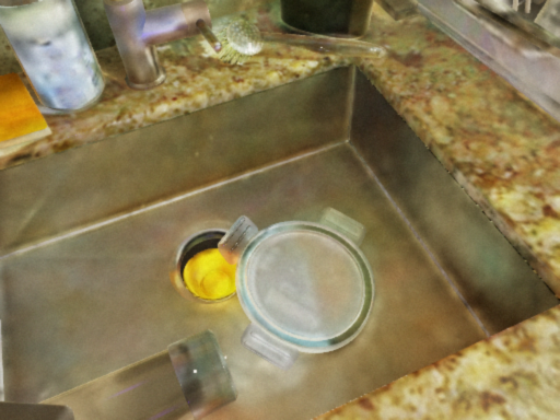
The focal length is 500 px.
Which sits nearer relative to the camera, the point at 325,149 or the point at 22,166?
the point at 22,166

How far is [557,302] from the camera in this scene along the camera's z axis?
1.425ft

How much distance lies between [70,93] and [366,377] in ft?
1.489

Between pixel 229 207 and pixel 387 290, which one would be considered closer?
pixel 387 290

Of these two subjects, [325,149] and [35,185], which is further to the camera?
[325,149]

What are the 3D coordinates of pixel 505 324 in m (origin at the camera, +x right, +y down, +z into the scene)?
(0.233, 0.118, 0.515)

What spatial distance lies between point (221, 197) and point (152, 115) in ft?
0.510

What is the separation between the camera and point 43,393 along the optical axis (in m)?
0.534

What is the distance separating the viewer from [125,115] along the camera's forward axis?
0.579m

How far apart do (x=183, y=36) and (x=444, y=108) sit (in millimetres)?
310

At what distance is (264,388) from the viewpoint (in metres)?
0.525

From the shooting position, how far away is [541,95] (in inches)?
20.25

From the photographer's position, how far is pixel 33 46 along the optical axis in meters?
0.514

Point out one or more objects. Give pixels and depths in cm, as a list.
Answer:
- tap lever (207, 35): 54.8 cm
- round lid (315, 286): 57.7 cm
- dish brush (247, 46): 61.5 cm

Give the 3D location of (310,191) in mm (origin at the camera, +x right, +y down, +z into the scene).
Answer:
(42, -25, 688)

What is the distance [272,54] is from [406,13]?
177 millimetres

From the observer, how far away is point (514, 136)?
0.529 metres

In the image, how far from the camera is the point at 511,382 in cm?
37.2
